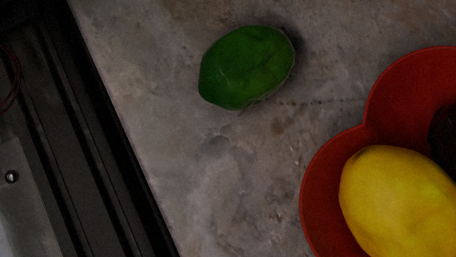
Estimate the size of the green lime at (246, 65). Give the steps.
Physical size ~ 6.8 cm
Opposite edges: (202, 98), (286, 36)
Apparent size = sqrt((286 - 202)**2 + (98 - 36)**2) = 104 px
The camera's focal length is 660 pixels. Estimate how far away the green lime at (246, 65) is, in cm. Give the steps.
Distance = focal length * physical size / apparent size = 660 * 6.8 / 104 = 43.2 cm
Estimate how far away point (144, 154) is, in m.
0.459
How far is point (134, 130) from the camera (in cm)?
46.4
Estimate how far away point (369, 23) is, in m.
0.463
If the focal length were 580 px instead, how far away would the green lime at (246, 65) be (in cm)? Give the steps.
Distance = focal length * physical size / apparent size = 580 * 6.8 / 104 = 37.9 cm
